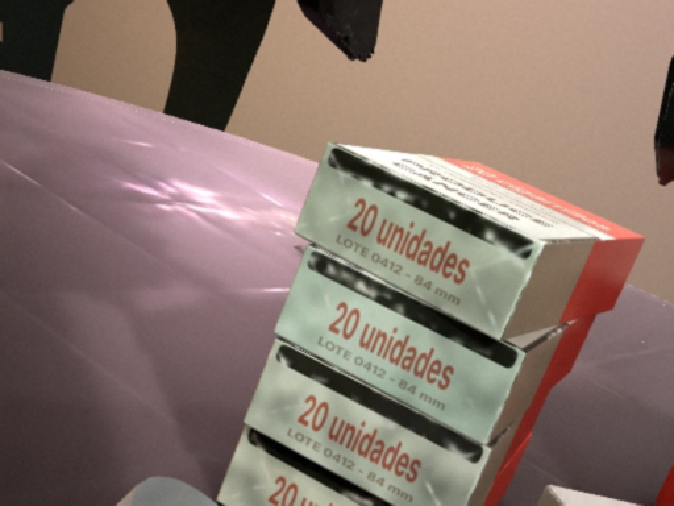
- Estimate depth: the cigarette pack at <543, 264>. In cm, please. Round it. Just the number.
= 21
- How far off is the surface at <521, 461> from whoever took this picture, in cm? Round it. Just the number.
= 35
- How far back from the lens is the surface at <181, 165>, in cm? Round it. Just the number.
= 60
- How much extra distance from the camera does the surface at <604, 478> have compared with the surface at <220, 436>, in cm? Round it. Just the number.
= 8
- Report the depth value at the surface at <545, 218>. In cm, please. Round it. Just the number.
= 25
